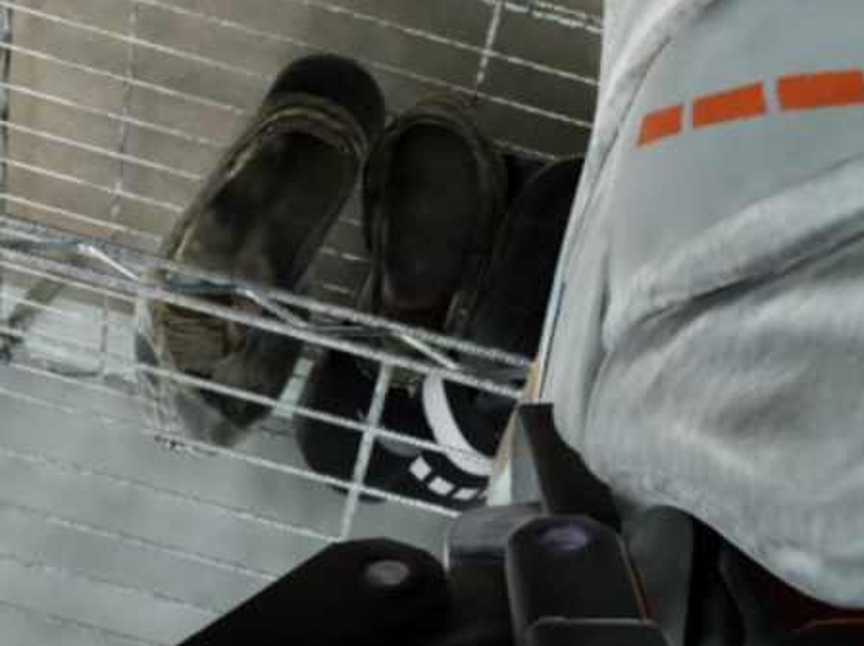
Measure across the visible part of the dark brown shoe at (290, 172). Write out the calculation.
Physical size: about 8.8 cm
Edges: (231, 147), (349, 198)
Apparent size = sqrt((349 - 231)^2 + (198 - 147)^2) = 129 px
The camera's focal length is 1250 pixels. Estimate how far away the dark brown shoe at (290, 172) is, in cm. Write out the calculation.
Depth = focal length * physical size / apparent size = 1250 * 8.8 / 129 = 85.3 cm
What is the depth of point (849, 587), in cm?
10.0
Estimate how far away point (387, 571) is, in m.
0.12
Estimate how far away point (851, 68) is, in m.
0.11
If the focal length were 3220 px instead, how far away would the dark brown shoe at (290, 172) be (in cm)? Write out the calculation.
Depth = focal length * physical size / apparent size = 3220 * 8.8 / 129 = 219.7 cm
